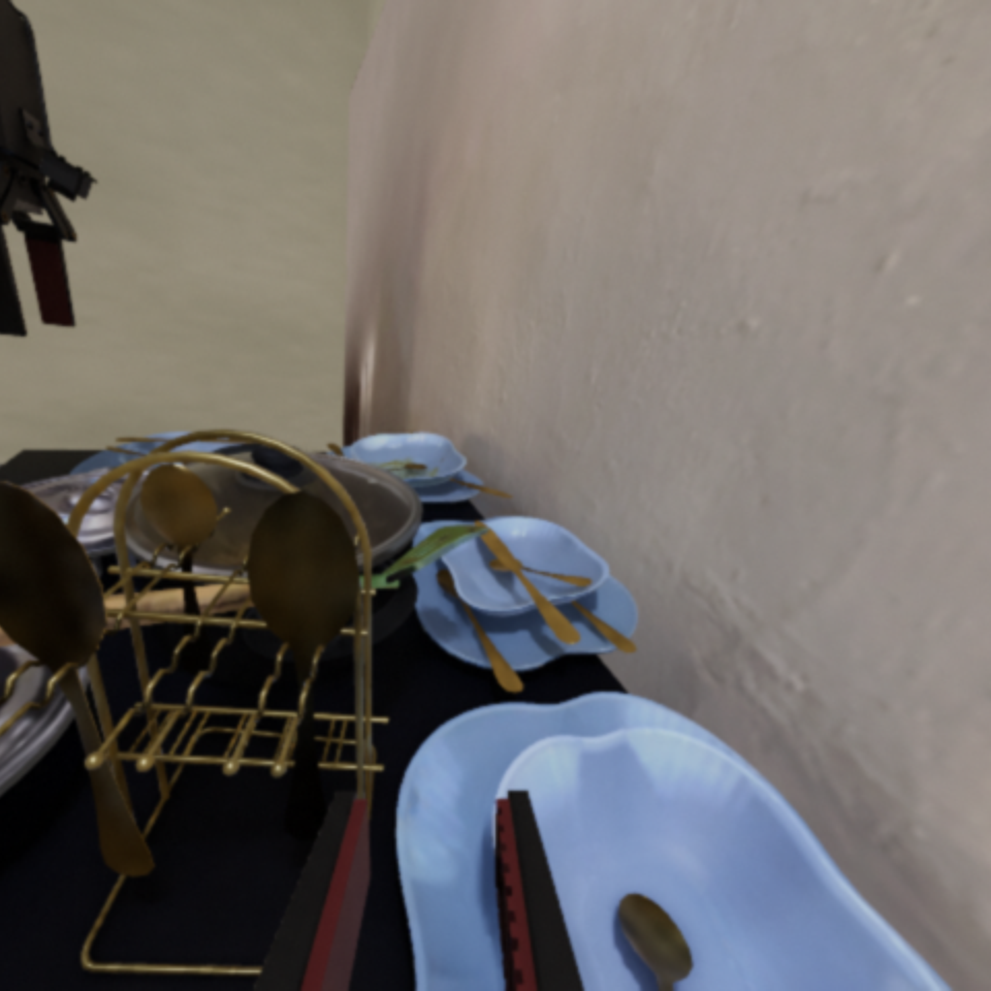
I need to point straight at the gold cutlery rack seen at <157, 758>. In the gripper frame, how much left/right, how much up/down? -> left by 0.127 meters / down by 0.049 meters
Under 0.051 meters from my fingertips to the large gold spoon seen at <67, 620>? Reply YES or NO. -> NO
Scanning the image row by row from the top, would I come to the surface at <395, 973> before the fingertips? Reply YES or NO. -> NO
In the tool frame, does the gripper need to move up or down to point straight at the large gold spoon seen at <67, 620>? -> up
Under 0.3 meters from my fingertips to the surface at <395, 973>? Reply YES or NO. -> YES
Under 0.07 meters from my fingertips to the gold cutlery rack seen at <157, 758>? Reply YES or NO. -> NO
